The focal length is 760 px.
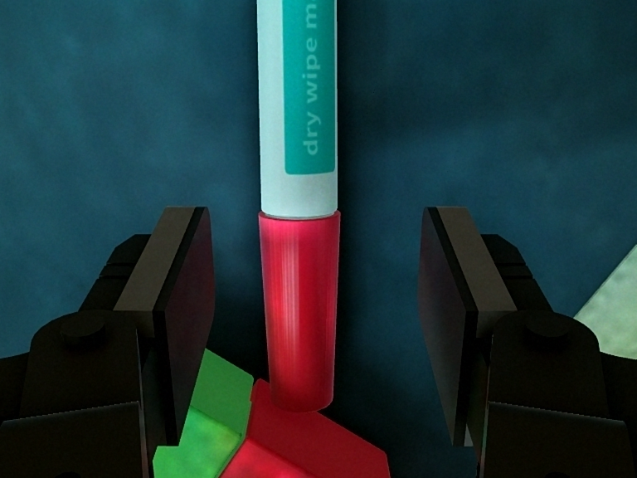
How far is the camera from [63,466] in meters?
0.062

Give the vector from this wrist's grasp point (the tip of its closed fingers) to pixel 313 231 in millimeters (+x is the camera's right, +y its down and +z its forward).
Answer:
(-1, -7, 34)

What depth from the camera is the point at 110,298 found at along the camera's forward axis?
4.21 inches

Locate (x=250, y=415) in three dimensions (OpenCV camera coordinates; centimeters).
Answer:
(-1.6, 4.0, 17.1)

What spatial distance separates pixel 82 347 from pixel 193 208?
0.043 meters

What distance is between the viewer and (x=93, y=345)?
0.087m

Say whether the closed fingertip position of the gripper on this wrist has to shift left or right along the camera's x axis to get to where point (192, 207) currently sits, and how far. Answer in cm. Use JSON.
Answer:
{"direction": "left", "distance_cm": 2.1}

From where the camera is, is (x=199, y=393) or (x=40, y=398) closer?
(x=40, y=398)

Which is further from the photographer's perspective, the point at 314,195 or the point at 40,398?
the point at 314,195

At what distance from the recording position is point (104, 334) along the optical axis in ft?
0.293

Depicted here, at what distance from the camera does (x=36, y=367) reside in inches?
3.28

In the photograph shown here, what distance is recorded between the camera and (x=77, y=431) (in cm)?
6.6

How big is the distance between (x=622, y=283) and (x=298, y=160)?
0.283 feet

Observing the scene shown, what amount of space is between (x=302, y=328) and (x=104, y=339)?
8.4cm

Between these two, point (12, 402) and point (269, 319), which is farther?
point (269, 319)

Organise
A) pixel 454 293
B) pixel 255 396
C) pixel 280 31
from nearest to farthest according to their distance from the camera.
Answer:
pixel 454 293, pixel 280 31, pixel 255 396

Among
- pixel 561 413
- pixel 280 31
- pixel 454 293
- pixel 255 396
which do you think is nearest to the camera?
pixel 561 413

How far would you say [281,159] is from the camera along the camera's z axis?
161 millimetres

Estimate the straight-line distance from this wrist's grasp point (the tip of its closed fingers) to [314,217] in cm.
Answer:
3.7

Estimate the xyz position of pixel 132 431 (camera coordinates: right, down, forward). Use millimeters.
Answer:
(-16, 17, 66)

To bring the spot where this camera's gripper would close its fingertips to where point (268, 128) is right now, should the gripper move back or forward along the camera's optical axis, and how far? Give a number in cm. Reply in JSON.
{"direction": "forward", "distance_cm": 3.2}

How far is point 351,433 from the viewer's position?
0.192 meters

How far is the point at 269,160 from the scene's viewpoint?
163mm

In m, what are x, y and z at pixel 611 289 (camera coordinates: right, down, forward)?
(0.071, 0.012, 0.184)

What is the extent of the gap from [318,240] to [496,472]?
105 millimetres
